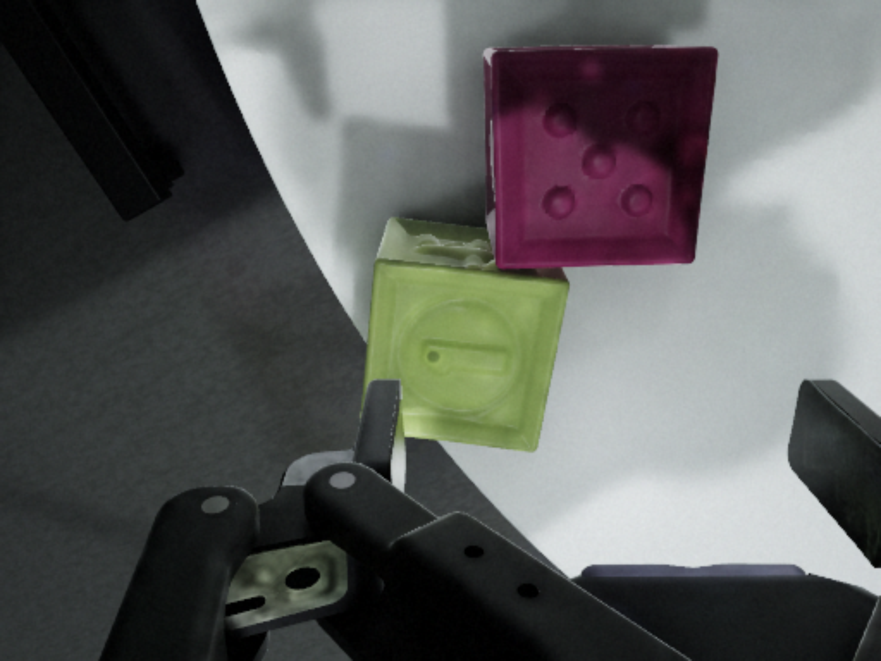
how much to move the arm left or right and up or down so it lines up with the magenta block near (553, 123)
A) 0.2 inches to the left, 2.3 inches down B) 0.2 inches to the left, 2.3 inches up
Answer: B)
How far do I shift left or right to line up with the spot at pixel (838, 560)?
A) 4.9 inches to the right B) 4.9 inches to the left
Answer: A)
Please report the left/right offset of the spot at pixel (716, 486) from the gripper.
A) 2.8 inches to the right B) 2.8 inches to the left
Answer: A)
